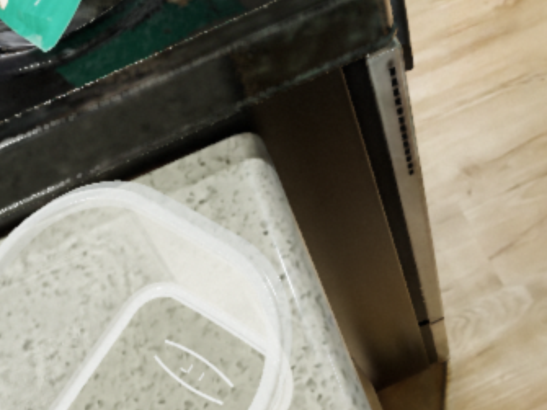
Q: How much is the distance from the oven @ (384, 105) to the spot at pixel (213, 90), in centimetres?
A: 11.9
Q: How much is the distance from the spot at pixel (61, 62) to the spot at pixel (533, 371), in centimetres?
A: 97.1
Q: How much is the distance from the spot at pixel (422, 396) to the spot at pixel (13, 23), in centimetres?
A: 94.9
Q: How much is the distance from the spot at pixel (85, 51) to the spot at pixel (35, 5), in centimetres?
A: 3.4
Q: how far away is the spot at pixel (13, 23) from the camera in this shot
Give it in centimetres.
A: 34.4
